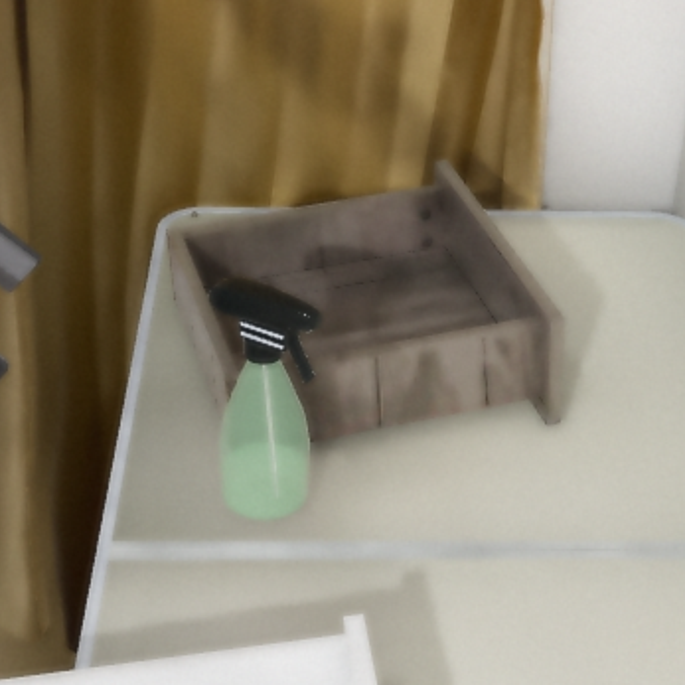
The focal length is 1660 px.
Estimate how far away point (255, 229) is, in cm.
165.9
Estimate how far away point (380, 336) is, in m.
1.60
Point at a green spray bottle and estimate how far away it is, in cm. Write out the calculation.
Location: (245, 443)
Edge pixels: (219, 441), (309, 441)
Size in the image = 309 − 219 = 90 px
Real size ≈ 7.4 cm
Distance from the camera = focal length × real size ÷ size in the image = 1660 × 7.4 ÷ 90 = 136.5 cm
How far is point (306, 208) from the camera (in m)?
1.67
